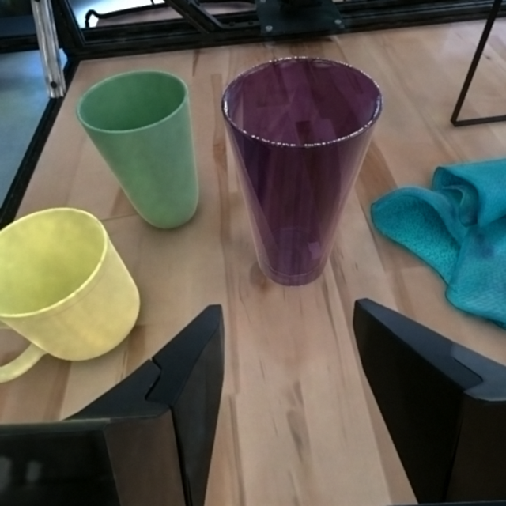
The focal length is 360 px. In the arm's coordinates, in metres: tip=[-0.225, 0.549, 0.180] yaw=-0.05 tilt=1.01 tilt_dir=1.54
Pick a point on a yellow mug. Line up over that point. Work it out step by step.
Yellow mug: pixel (89, 305)
Where the gripper would land: (283, 428)
Gap right in the image ≈ -0.117 m
Gap up in the image ≈ 0.062 m
Image right, in the arm's axes = (cos(yaw), sin(yaw)) = (cos(-0.05), sin(-0.05)) = (0.999, -0.050)
Image up, in the arm's axes = (-sin(yaw), cos(yaw)) = (0.050, 0.999)
Move = gap right · image right + gap up · image up = -0.117 · (0.999, -0.050) + 0.062 · (0.050, 0.999) = (-0.114, 0.068) m
New position = tip + move = (-0.225, 0.549) + (-0.114, 0.068) = (-0.339, 0.617) m
Length of the move = √((-0.114)² + 0.068²) = 0.133 m
Already lined up (within 0.02 m)? 0.133 ≥ 0.02, so no
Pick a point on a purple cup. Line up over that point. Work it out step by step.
Purple cup: pixel (296, 110)
Where the gripper would land: (283, 428)
Gap right in the image ≈ 0.023 m
Gap up in the image ≈ 0.178 m
Image right, in the arm's axes = (cos(yaw), sin(yaw)) = (cos(-0.05), sin(-0.05)) = (0.999, -0.050)
Image up, in the arm's axes = (-sin(yaw), cos(yaw)) = (0.050, 0.999)
Move = gap right · image right + gap up · image up = 0.023 · (0.999, -0.050) + 0.178 · (0.050, 0.999) = (0.032, 0.177) m
New position = tip + move = (-0.225, 0.549) + (0.032, 0.177) = (-0.193, 0.726) m
Length of the move = √(0.032² + 0.177²) = 0.180 m
Already lined up (within 0.02 m)? 0.180 ≥ 0.02, so no
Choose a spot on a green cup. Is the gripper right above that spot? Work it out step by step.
Green cup: pixel (131, 106)
Where the gripper would land: (283, 428)
Gap right in the image ≈ -0.113 m
Gap up in the image ≈ 0.246 m
Image right, in the arm's axes = (cos(yaw), sin(yaw)) = (cos(-0.05), sin(-0.05)) = (0.999, -0.050)
Image up, in the arm's axes = (-sin(yaw), cos(yaw)) = (0.050, 0.999)
Move = gap right · image right + gap up · image up = -0.113 · (0.999, -0.050) + 0.246 · (0.050, 0.999) = (-0.101, 0.251) m
New position = tip + move = (-0.225, 0.549) + (-0.101, 0.251) = (-0.326, 0.800) m
Length of the move = √((-0.101)² + 0.251²) = 0.271 m
Lined up (within 0.02 m)? 0.271 ≥ 0.02, so no
